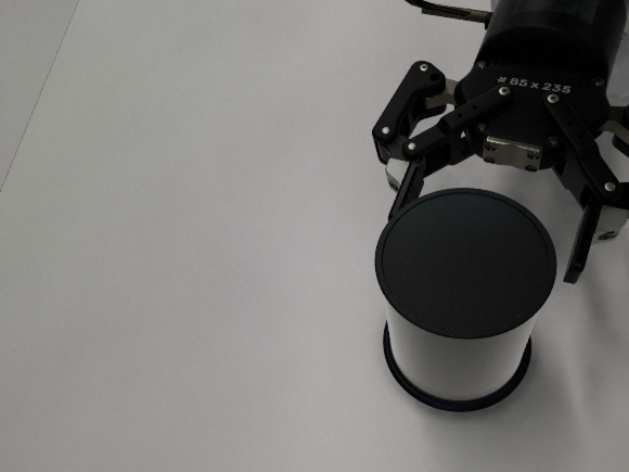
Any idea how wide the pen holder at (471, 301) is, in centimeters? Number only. 7.6
